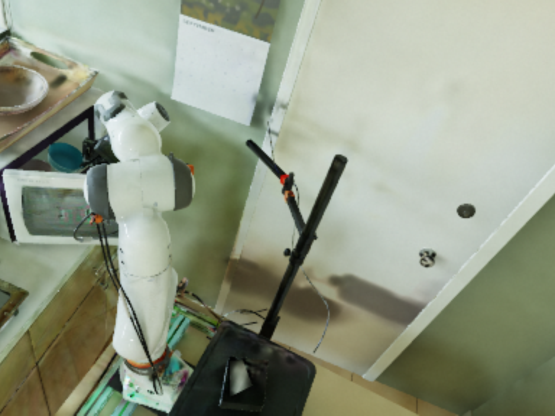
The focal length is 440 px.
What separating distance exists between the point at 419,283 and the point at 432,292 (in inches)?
2.68

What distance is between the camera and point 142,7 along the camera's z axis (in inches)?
54.93

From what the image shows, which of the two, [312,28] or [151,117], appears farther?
[312,28]

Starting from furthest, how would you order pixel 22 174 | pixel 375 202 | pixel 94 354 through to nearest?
1. pixel 94 354
2. pixel 375 202
3. pixel 22 174

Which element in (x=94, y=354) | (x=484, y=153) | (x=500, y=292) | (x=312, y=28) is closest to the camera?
(x=312, y=28)

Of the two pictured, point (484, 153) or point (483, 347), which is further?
point (483, 347)

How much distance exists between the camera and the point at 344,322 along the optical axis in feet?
7.00

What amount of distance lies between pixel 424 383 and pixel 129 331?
5.983 feet

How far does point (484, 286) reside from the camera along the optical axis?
1.77 m

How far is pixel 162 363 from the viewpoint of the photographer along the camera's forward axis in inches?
45.57

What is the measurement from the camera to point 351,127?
1472 mm

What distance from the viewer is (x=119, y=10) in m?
1.42

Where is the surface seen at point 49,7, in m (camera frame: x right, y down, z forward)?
(-0.792, -0.697, 1.477)

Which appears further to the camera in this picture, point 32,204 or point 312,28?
point 312,28

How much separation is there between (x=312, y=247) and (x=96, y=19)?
46.87 inches

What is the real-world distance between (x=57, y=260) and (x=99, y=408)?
0.46 metres

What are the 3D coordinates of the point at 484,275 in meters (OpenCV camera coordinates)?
(0.786, 0.256, 1.731)

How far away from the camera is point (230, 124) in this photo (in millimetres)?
1594

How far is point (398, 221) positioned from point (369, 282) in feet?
1.21

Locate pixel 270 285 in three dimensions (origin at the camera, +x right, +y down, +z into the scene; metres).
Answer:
(-0.033, 0.370, 2.104)

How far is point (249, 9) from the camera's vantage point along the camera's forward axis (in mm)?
1305

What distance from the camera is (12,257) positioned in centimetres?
128.6

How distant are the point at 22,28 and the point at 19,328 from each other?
1.10m
